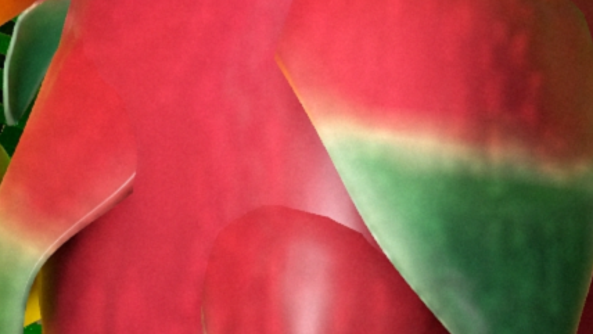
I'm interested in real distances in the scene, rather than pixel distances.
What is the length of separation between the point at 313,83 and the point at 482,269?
2.4 cm

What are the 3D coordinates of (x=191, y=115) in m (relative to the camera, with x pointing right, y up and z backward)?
(-0.011, 0.005, -0.104)

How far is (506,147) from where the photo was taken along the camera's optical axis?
0.296 ft

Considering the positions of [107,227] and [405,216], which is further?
[107,227]

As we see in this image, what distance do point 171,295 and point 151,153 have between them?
1.6 cm

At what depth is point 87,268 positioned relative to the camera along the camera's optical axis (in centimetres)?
11.4

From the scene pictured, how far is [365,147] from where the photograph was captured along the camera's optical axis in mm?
90

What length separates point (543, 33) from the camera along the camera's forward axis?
0.317 feet

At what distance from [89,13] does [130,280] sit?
0.032 meters

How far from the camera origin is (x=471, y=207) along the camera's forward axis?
8.7 cm

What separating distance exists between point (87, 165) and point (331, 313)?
0.107ft

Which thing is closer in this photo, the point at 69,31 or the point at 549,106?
the point at 549,106

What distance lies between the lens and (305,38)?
9.7 centimetres

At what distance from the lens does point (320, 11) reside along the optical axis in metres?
0.096

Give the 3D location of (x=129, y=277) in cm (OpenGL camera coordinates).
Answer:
(-1.8, -1.2, -11.0)

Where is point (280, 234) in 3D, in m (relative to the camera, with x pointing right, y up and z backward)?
(-0.002, -0.007, -0.100)

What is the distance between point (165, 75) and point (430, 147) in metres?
0.032

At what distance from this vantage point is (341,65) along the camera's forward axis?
0.094m

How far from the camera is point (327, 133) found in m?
0.092

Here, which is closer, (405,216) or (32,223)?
(405,216)
